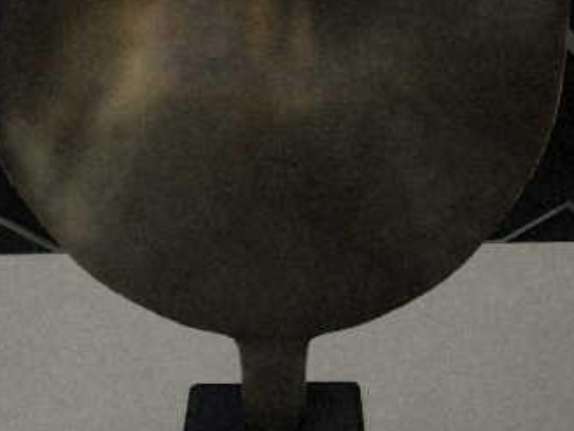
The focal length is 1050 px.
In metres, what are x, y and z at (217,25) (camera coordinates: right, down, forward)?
(-0.005, -0.013, 0.073)

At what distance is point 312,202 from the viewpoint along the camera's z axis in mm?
84

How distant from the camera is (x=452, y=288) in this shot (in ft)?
1.303

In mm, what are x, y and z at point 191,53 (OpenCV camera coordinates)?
(-7, -11, 75)

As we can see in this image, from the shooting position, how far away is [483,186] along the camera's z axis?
76mm

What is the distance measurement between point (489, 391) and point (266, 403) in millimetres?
290

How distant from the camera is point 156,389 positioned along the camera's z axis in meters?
0.367

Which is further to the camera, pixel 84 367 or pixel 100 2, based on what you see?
pixel 84 367

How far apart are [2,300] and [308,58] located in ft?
1.106

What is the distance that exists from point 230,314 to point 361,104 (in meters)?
0.022

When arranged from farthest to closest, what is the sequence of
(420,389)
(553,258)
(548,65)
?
(553,258) > (420,389) > (548,65)

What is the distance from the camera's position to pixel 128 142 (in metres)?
0.078

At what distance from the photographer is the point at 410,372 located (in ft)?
1.222

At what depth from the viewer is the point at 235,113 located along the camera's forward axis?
79 mm

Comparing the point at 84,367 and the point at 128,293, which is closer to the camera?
the point at 128,293

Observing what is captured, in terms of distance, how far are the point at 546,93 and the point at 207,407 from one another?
0.148ft

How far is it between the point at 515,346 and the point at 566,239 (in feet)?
0.182

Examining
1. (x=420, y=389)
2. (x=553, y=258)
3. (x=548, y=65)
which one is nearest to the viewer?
(x=548, y=65)

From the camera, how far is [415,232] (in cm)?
8.2

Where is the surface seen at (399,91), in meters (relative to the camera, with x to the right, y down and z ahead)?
(0.008, -0.009, 0.076)

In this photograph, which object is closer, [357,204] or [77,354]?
[357,204]

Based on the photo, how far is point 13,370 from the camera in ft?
1.220

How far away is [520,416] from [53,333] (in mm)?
169
